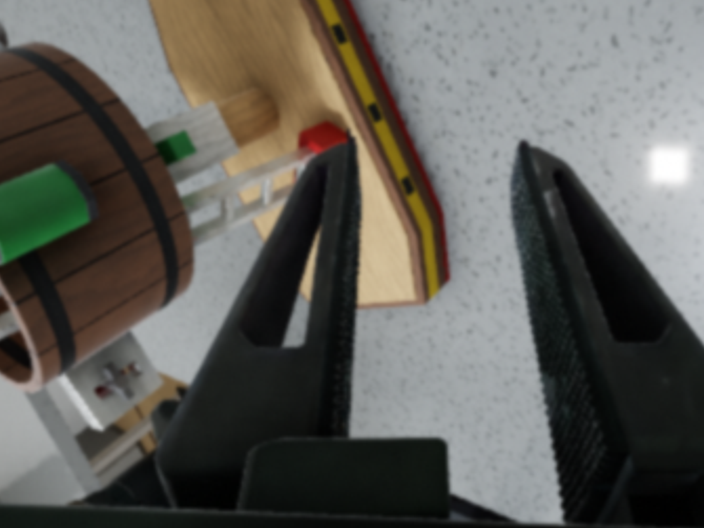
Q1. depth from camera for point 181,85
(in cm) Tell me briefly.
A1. It's 31.7 cm away.

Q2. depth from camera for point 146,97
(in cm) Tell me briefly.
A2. It's 39.3 cm away.

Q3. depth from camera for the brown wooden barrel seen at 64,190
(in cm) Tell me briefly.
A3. It's 16.0 cm away.

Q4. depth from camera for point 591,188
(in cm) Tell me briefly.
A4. It's 22.5 cm away.

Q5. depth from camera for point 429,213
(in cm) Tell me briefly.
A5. It's 27.4 cm away.

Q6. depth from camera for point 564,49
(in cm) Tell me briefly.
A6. It's 20.4 cm away.

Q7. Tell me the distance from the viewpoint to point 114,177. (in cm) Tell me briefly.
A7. Close to 18.8 cm.

